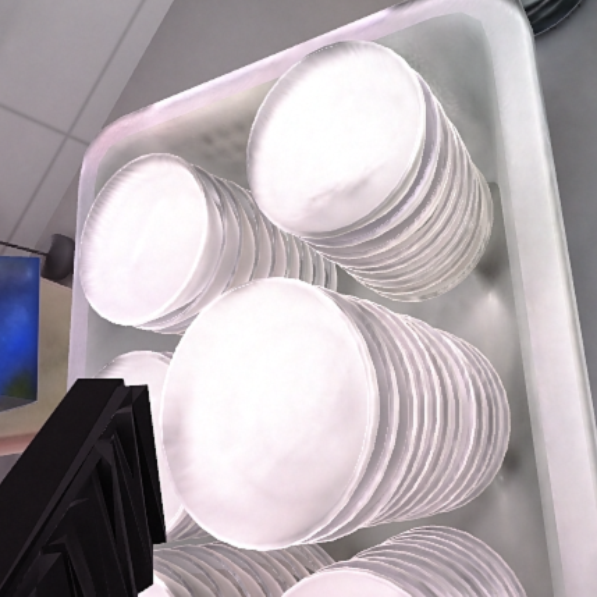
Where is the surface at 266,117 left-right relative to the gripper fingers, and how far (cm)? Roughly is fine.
4 cm left

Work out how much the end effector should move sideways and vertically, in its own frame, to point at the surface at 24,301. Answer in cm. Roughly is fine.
18 cm left, then 9 cm down

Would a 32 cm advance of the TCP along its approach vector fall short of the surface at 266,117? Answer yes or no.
no

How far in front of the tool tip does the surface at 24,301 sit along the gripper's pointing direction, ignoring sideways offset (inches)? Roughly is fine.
9 in

